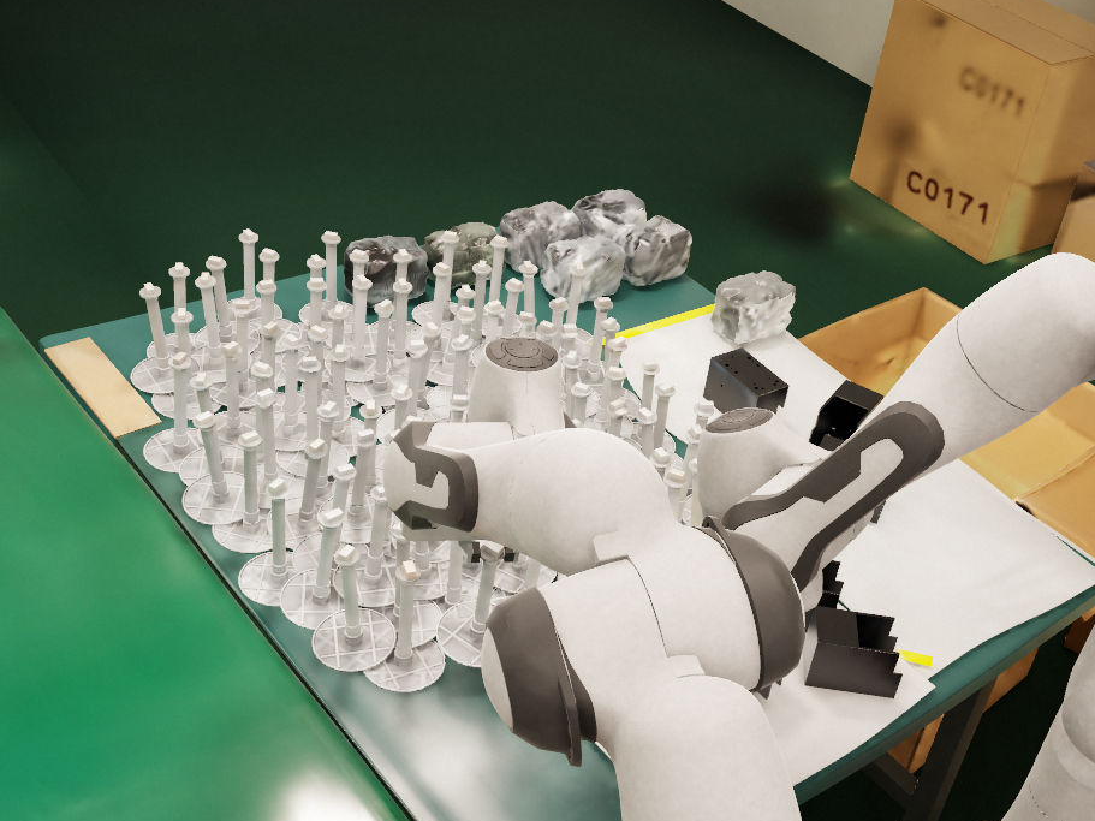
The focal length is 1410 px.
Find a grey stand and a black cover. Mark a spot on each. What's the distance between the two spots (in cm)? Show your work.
Grey stand: pixel (224, 492), depth ≈ 179.7 cm
Black cover: pixel (868, 668), depth ≈ 166.1 cm
Difference across the image ≈ 81.9 cm
Depth difference = 179.7 − 166.1 = 13.6 cm
Total distance = √(difference across the image² + depth difference²) = √(81.9² + 13.6²) = 83.0 cm
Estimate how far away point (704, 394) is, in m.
2.141
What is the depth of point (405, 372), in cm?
210.0
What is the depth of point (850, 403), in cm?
212.0
